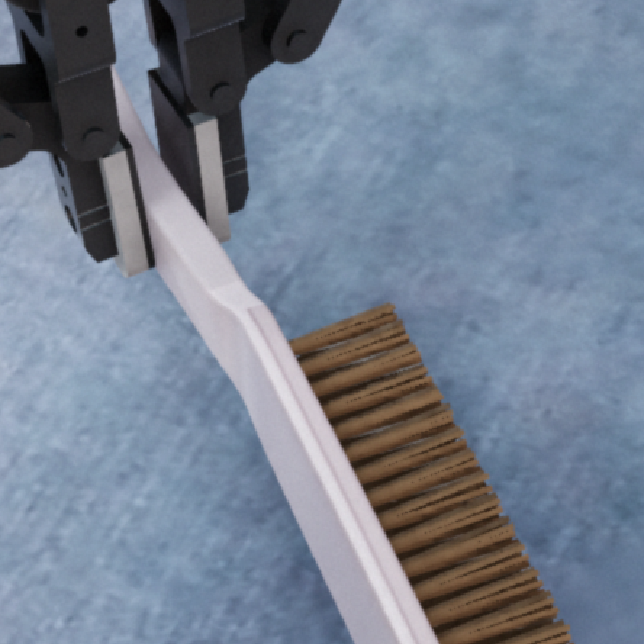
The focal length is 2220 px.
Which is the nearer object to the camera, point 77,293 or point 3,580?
point 3,580

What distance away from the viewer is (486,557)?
41.3 centimetres

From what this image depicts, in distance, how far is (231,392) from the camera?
0.512 metres

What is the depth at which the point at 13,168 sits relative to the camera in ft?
1.804

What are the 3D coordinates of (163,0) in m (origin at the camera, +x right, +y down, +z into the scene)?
(-0.032, -0.065, 0.446)

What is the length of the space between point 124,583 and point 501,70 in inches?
6.46

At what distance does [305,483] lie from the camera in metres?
0.433

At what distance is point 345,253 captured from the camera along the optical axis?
0.530 meters

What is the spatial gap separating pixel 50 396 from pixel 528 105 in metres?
0.139

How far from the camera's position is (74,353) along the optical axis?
0.521 meters

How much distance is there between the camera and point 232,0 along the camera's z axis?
43.5 cm

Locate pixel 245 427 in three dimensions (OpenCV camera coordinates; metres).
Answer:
(-0.017, 0.024, 0.507)

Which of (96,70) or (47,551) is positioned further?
(47,551)

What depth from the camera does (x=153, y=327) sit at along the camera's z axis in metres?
0.523

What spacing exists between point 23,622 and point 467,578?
0.120 meters

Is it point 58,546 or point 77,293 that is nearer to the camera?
point 58,546

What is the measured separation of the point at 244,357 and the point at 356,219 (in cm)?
9.2
